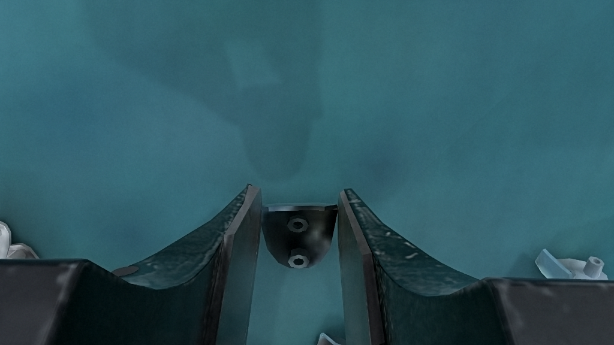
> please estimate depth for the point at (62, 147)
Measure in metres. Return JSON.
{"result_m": 0.167}
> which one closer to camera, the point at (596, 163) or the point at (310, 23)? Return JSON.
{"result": "point at (310, 23)"}
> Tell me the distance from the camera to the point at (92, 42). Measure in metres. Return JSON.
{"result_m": 0.154}
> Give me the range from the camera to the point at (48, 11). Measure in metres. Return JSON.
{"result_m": 0.150}
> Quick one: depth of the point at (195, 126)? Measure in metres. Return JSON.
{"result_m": 0.167}
